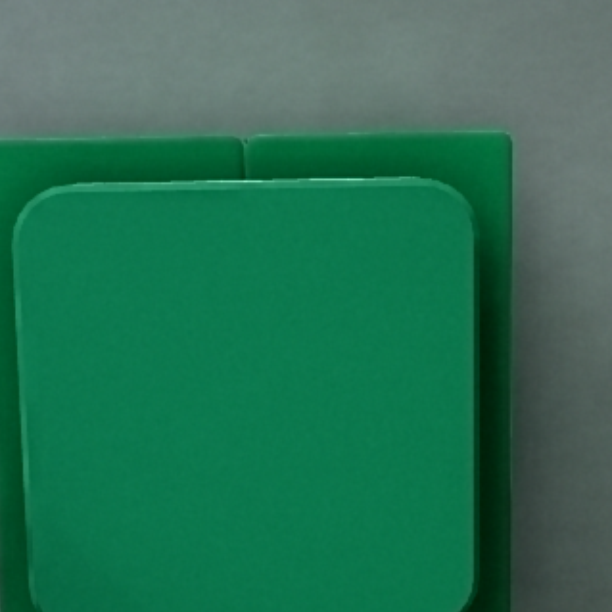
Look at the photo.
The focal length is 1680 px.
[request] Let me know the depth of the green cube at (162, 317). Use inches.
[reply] Its depth is about 3.8 in.
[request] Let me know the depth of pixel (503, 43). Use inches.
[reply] Its depth is about 5.4 in.
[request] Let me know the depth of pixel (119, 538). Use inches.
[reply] Its depth is about 3.8 in.
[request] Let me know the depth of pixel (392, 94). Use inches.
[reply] Its depth is about 5.4 in.
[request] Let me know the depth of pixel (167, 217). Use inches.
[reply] Its depth is about 3.8 in.
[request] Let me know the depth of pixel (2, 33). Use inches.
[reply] Its depth is about 5.4 in.
